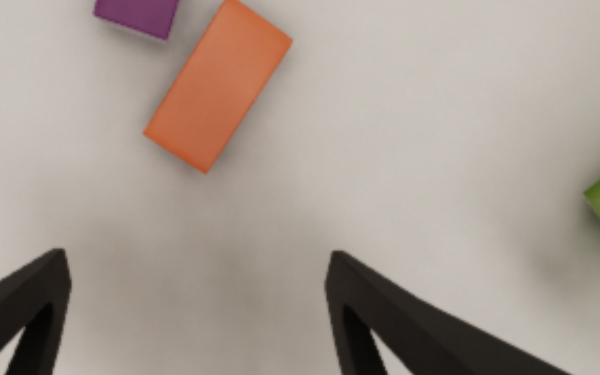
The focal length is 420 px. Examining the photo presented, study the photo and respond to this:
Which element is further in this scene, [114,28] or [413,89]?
[413,89]

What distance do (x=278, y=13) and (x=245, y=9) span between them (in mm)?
21

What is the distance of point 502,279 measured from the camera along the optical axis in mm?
209

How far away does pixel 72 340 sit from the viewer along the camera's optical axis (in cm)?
16.8

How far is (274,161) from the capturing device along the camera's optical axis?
17.6 cm

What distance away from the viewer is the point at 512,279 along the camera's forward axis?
0.690ft

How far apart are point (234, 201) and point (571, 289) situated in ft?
0.513

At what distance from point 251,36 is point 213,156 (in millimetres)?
45

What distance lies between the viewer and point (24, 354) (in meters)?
0.085

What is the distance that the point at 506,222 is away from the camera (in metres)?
0.204

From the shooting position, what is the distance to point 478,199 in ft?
0.654

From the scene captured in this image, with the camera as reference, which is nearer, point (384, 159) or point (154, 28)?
point (154, 28)

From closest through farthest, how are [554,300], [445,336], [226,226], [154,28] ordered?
1. [445,336]
2. [154,28]
3. [226,226]
4. [554,300]

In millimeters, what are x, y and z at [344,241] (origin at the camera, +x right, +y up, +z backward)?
(16, -23, -189)

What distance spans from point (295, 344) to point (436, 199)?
88 mm

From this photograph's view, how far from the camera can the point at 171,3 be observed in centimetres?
14.2

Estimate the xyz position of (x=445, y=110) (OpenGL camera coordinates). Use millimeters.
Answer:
(55, 31, -188)

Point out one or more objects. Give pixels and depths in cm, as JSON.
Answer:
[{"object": "orange block", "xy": [203, 89], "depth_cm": 14.9}]
